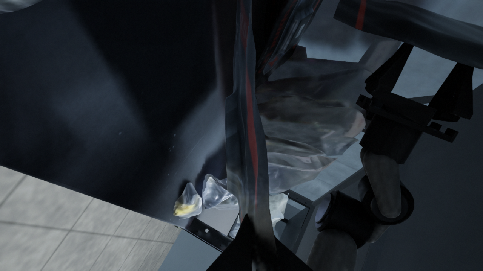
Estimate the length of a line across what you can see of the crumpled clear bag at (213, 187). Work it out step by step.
True span ~ 6.1 cm
Edge pixels: (208, 173), (219, 203)
Span in the image = sqrt((219 - 208)**2 + (203 - 173)**2) = 32 px
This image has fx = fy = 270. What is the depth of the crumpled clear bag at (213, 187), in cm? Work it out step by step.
Distance from the camera = focal length * true span / span in the image = 270 * 6.1 / 32 = 51.5 cm
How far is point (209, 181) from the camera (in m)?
0.478
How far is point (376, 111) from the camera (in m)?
0.312
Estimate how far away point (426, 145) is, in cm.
59.0
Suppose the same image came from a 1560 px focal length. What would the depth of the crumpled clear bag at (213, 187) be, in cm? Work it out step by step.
Distance from the camera = focal length * true span / span in the image = 1560 * 6.1 / 32 = 297.4 cm
